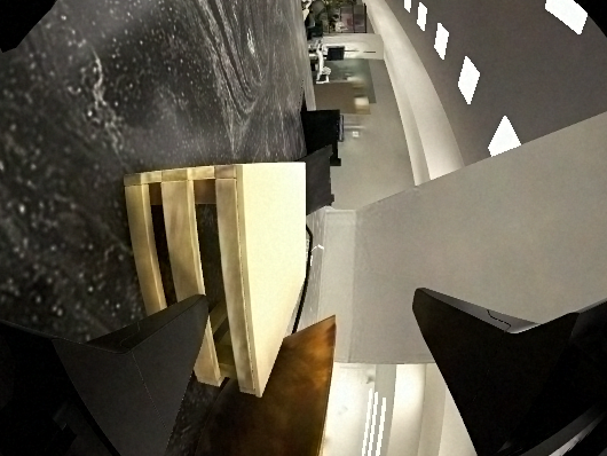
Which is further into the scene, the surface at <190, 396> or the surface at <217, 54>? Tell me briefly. Probably the surface at <217, 54>.
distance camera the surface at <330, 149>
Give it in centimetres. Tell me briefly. Maybe 53.4 cm.
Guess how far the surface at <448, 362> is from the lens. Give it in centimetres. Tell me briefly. About 7.9 cm from the camera.
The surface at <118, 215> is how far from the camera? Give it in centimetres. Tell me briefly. The depth is 10.1 cm.
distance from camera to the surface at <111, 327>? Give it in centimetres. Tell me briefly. The camera is 9.3 cm from the surface at <111, 327>.
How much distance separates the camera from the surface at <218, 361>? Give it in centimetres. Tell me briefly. Depth: 12.4 cm.
